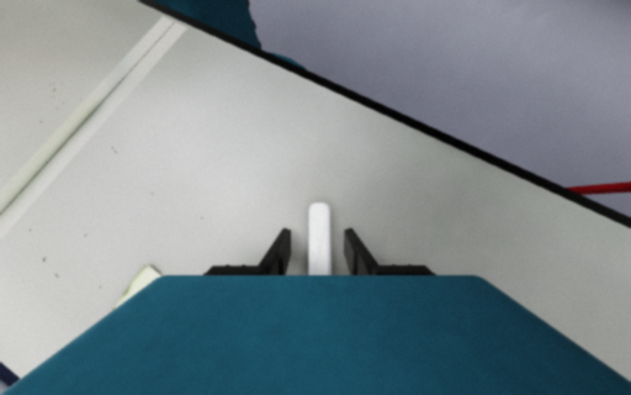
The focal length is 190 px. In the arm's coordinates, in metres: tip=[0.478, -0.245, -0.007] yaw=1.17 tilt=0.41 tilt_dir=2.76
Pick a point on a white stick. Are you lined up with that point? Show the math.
White stick: pixel (321, 235)
Going straight down, the gripper lands at: (317, 240)
Offset right in the image: about 0.003 m
Offset up in the image: about 0.005 m
Image right, in the arm's axes = (cos(yaw), sin(yaw)) = (cos(1.17), sin(1.17)) = (0.390, 0.921)
Image up, in the arm's axes = (-sin(yaw), cos(yaw)) = (-0.921, 0.390)
Move = offset right * image right + offset up * image up = 0.003 * (0.390, 0.921) + 0.005 * (-0.921, 0.390) = (-0.003, 0.005) m
Target = tip + move = (0.478, -0.245) + (-0.003, 0.005) = (0.475, -0.240) m
Length of the move = sqrt((-0.003)^2 + 0.005^2) = 0.006 m
Lined up (within 0.02 m)? 0.006 < 0.02, so yes
